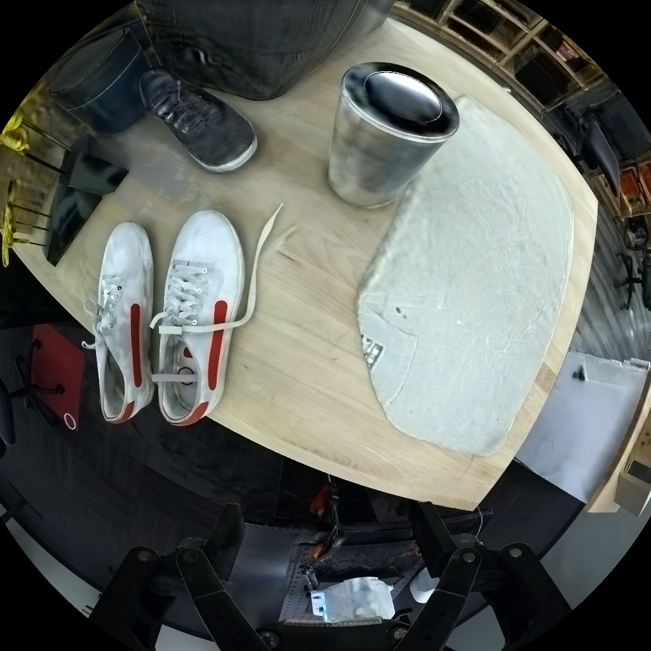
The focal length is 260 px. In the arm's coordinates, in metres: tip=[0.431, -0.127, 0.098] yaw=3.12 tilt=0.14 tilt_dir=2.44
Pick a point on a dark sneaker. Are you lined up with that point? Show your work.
Dark sneaker: at (199, 112)
Where the gripper would land: (309, 388)
Offset right in the image ≈ -0.134 m
Offset up in the image ≈ 0.334 m
Image right, in the arm's axes = (cos(yaw), sin(yaw)) = (cos(3.12), sin(3.12)) = (-1.000, 0.022)
Image up, in the arm's axes = (-sin(yaw), cos(yaw)) = (-0.022, -1.000)
Move = offset right × image right + offset up × image up = -0.134 × (-1.000, 0.022) + 0.334 × (-0.022, -1.000) = (0.127, -0.337) m
New position = tip + move = (0.431, -0.127) + (0.127, -0.337) = (0.558, -0.464) m
Length of the move = √(0.127² + (-0.337)²) = 0.360 m
Lined up (within 0.02 m)? 0.360 ≥ 0.02, so no
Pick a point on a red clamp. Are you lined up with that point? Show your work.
Red clamp: at (330, 498)
Where the gripper would land: (309, 388)
Offset right in the image ≈ 0.037 m
Offset up in the image ≈ -0.256 m
Image right, in the arm's axes = (cos(yaw), sin(yaw)) = (cos(3.12), sin(3.12)) = (-1.000, 0.022)
Image up, in the arm's axes = (-sin(yaw), cos(yaw)) = (-0.022, -1.000)
Move = offset right × image right + offset up × image up = 0.037 × (-1.000, 0.022) + (-0.256) × (-0.022, -1.000) = (-0.031, 0.257) m
New position = tip + move = (0.431, -0.127) + (-0.031, 0.257) = (0.400, 0.130) m
Length of the move = √((-0.031)² + 0.257²) = 0.259 m
Lined up (within 0.02 m)? 0.259 ≥ 0.02, so no
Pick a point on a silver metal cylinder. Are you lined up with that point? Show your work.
Silver metal cylinder: at (366, 162)
Where the gripper would land: (309, 388)
Offset right in the image ≈ 0.044 m
Offset up in the image ≈ 0.227 m
Image right, in the arm's axes = (cos(yaw), sin(yaw)) = (cos(3.12), sin(3.12)) = (-1.000, 0.022)
Image up, in the arm's axes = (-sin(yaw), cos(yaw)) = (-0.022, -1.000)
Move = offset right × image right + offset up × image up = 0.044 × (-1.000, 0.022) + 0.227 × (-0.022, -1.000) = (-0.049, -0.226) m
New position = tip + move = (0.431, -0.127) + (-0.049, -0.226) = (0.382, -0.353) m
Length of the move = √((-0.049)² + (-0.226)²) = 0.231 m
Lined up (within 0.02 m)? 0.231 ≥ 0.02, so no
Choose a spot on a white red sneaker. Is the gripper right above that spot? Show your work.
White red sneaker: at (119, 328)
Where the gripper would land: (309, 388)
Offset right in the image ≈ -0.207 m
Offset up in the image ≈ 0.084 m
Image right, in the arm's axes = (cos(yaw), sin(yaw)) = (cos(3.12), sin(3.12)) = (-1.000, 0.022)
Image up, in the arm's axes = (-sin(yaw), cos(yaw)) = (-0.022, -1.000)
Move = offset right × image right + offset up × image up = -0.207 × (-1.000, 0.022) + 0.084 × (-0.022, -1.000) = (0.205, -0.089) m
New position = tip + move = (0.431, -0.127) + (0.205, -0.089) = (0.636, -0.216) m
Length of the move = √(0.205² + (-0.089)²) = 0.223 m
Lined up (within 0.02 m)? 0.223 ≥ 0.02, so no
